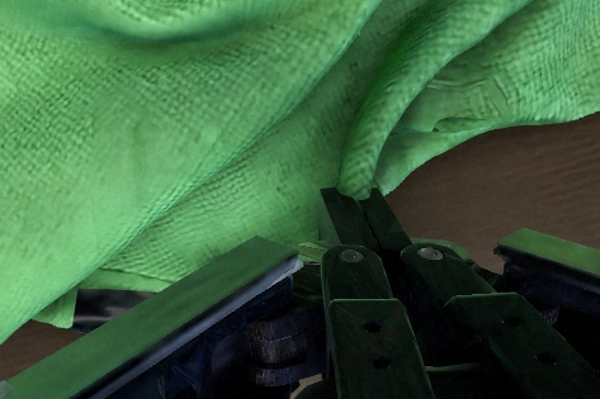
how far to strafe and how far to raise or lower to aim at the spot at pixel (226, 177)
Measure in centimeters. Leave out the unit. Use signs: + is right and up. [-3.2, +0.6]
What depth does the camera see the spot at pixel (226, 177) at? Measure in centimeters. Leave out the unit. 18.8
Find: distance between gripper tips and the spot at pixel (343, 91). Measure in centimeters. Leave out the unit. 3.7
